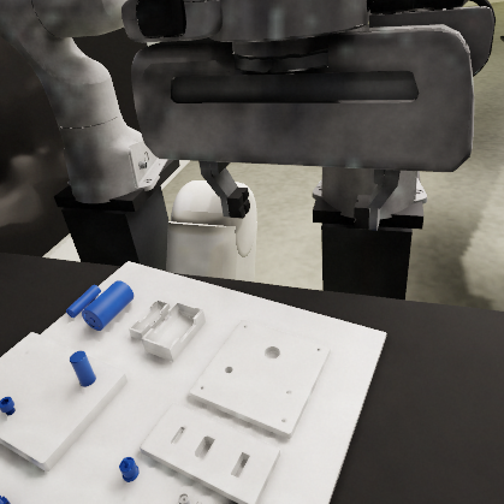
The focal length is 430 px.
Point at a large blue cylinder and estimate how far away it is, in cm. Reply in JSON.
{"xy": [119, 301], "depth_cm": 53.7}
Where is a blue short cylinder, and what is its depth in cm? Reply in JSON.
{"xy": [86, 368], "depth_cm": 43.3}
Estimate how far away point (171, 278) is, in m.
0.604
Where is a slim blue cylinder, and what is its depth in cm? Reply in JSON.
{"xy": [94, 289], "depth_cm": 57.7}
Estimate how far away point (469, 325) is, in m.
0.492
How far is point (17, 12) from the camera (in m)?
0.656
